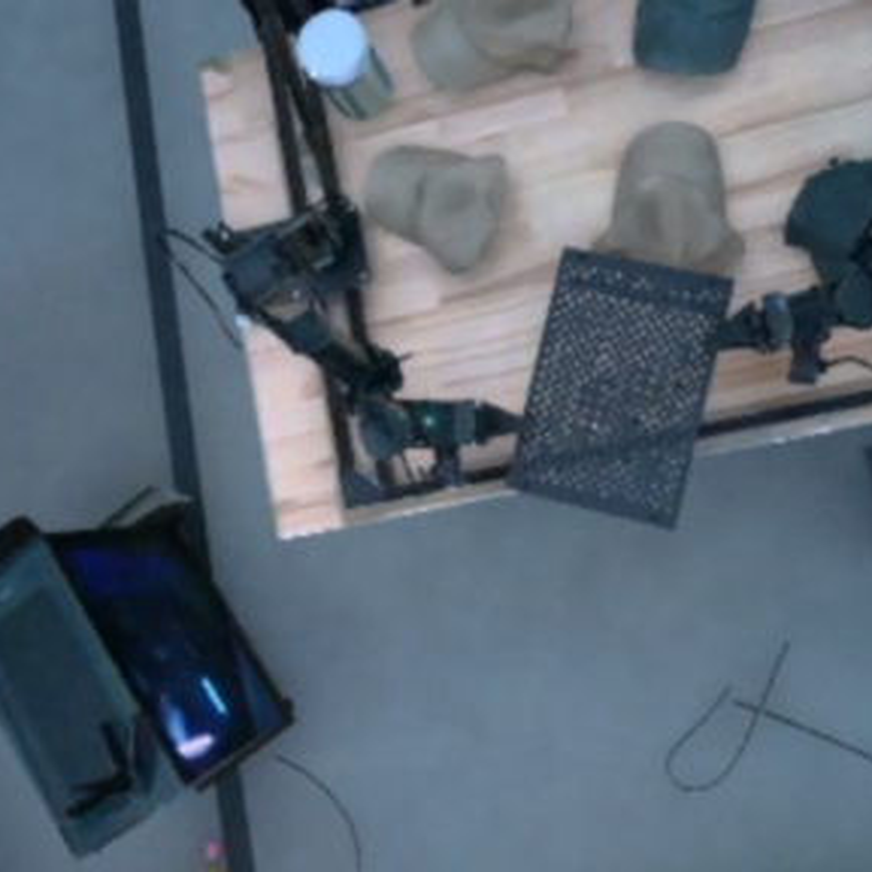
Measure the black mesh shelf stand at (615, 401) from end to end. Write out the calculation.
Physical size ≈ 31.8 cm
Opposite edges: (589, 508), (649, 263)
Size in the image = √((649 − 589)² + (508 − 263)²) = 252 px
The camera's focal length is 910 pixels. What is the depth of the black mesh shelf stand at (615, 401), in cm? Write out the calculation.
Distance from the camera = focal length × physical size / size in the image = 910 × 31.8 / 252 = 114.8 cm
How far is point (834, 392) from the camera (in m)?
1.227
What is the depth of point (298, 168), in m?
1.378
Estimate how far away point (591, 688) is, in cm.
206.4
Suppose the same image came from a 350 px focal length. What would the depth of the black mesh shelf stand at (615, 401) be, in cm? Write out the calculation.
Distance from the camera = focal length × physical size / size in the image = 350 × 31.8 / 252 = 44.2 cm
